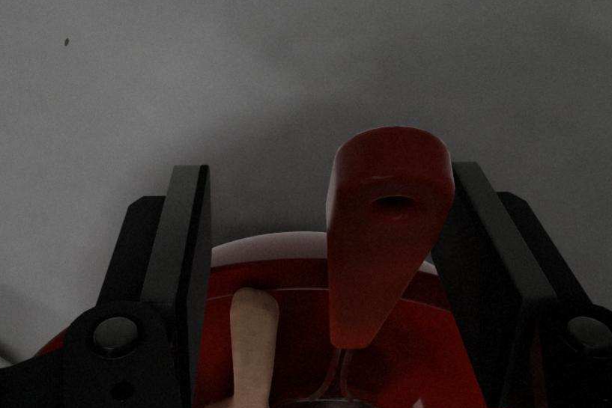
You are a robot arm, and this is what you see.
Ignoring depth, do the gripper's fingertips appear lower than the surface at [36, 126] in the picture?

yes

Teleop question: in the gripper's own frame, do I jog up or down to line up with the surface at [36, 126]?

down

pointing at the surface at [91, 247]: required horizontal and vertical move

2.4 inches to the left, 2.3 inches down

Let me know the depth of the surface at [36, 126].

around 7.2 inches

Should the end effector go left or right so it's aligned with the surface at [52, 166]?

left

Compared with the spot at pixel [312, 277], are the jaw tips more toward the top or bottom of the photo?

top

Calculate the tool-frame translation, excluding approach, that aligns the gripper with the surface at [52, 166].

2.7 inches to the left, 1.2 inches down

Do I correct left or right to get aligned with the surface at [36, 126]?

left

